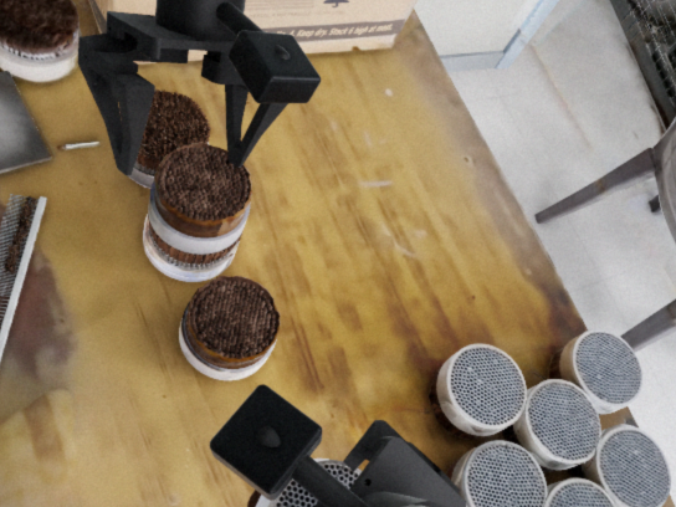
true distance the point at (x=175, y=133) to the point at (x=641, y=471): 548 millimeters.
the point at (x=3, y=29) range from camera: 682 millimeters.
the point at (x=628, y=459) depth estimate: 670 millimeters.
range to the point at (x=36, y=73): 715 millimeters.
which farther the point at (x=641, y=471) or the point at (x=505, y=237): The point at (x=505, y=237).
